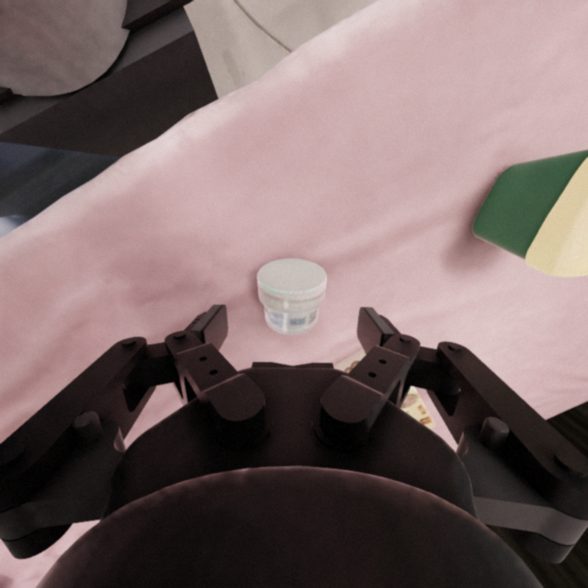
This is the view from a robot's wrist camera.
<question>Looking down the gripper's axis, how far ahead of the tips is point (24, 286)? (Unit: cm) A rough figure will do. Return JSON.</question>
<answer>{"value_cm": 3}</answer>
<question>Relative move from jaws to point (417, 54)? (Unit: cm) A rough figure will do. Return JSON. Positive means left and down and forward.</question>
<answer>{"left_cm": -9, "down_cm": -17, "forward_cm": 6}</answer>
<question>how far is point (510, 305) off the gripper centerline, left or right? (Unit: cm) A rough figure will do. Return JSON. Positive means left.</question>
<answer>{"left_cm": -28}</answer>
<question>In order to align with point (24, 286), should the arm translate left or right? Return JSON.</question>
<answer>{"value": "left"}</answer>
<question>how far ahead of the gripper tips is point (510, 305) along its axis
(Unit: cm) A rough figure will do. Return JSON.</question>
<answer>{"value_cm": 13}</answer>
